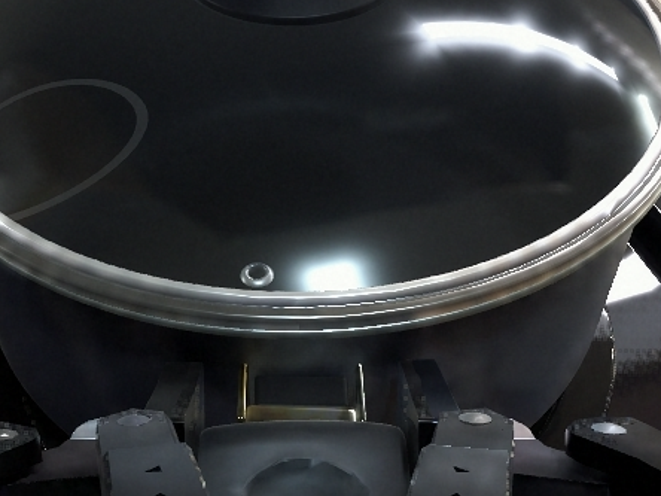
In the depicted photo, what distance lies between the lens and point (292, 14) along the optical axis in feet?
0.705

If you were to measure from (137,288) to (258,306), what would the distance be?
0.023 metres

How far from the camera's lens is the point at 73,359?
214 millimetres

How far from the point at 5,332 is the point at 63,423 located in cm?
2.7

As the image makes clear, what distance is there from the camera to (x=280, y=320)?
178 millimetres

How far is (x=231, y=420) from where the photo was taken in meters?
0.209

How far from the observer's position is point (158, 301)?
0.180 metres

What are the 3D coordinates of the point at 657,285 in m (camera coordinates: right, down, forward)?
(0.108, 0.012, 0.328)

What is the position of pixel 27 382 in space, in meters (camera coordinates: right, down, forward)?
(-0.078, 0.034, 0.246)

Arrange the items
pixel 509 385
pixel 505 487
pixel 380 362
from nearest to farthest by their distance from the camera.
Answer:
pixel 505 487 → pixel 380 362 → pixel 509 385

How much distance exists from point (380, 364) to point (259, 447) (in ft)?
0.117

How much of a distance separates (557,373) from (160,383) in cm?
10.9

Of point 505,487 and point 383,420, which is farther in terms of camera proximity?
point 383,420

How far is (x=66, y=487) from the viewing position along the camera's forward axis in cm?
14.0

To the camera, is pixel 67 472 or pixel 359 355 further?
pixel 359 355

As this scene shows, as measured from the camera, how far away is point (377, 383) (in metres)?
0.202

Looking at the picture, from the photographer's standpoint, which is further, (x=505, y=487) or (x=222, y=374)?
(x=222, y=374)

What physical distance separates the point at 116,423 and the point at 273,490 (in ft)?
0.112

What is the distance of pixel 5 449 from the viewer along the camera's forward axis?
0.136m

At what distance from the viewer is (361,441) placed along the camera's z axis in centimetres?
17.4

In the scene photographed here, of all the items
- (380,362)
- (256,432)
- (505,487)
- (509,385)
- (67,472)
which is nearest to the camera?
(505,487)

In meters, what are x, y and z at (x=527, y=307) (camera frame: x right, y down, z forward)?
(0.041, 0.012, 0.204)
